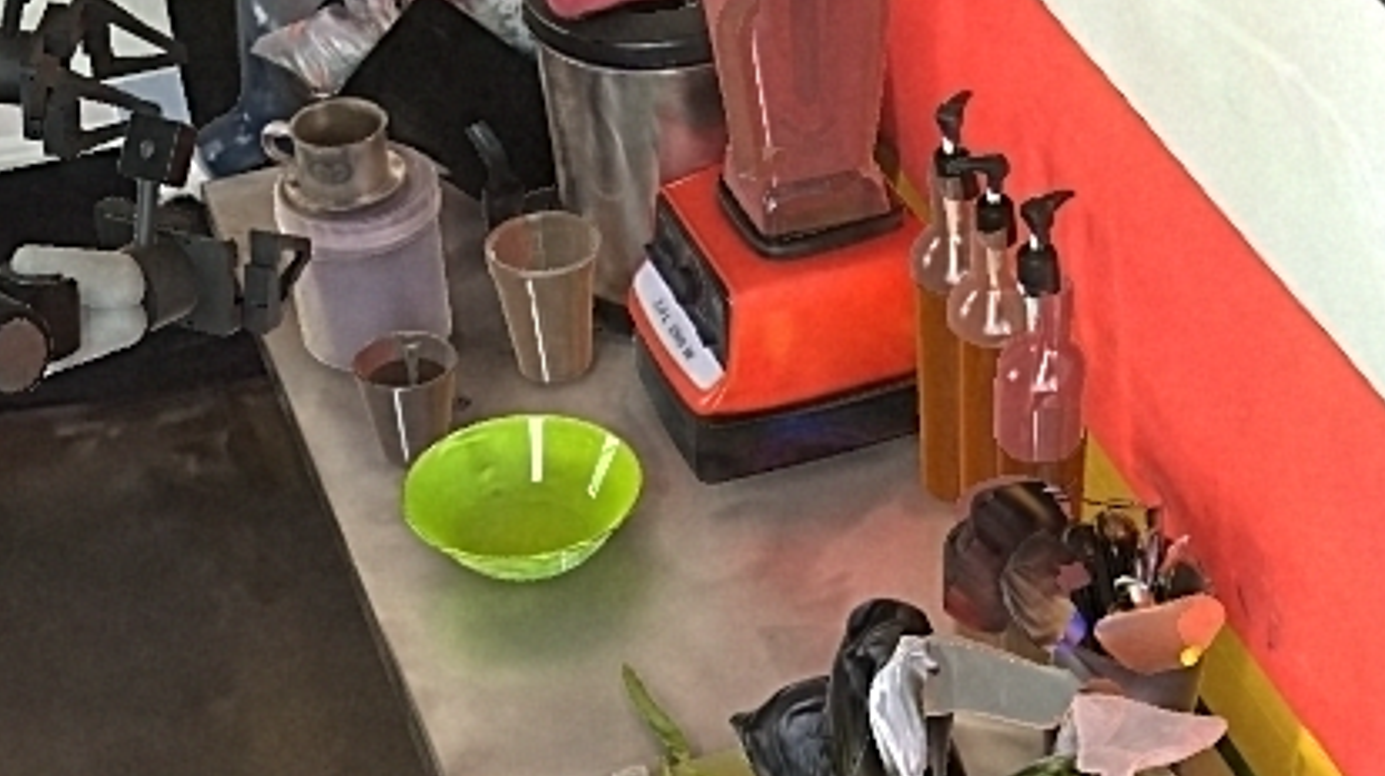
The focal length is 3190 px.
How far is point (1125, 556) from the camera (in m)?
2.148
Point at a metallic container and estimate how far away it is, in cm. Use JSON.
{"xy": [346, 172], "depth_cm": 247.7}
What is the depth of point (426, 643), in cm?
231.2
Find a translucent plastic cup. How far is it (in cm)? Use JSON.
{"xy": [533, 249], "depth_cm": 255.1}
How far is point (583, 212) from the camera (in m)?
2.598
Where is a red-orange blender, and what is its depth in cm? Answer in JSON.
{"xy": [764, 312], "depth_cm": 237.9}
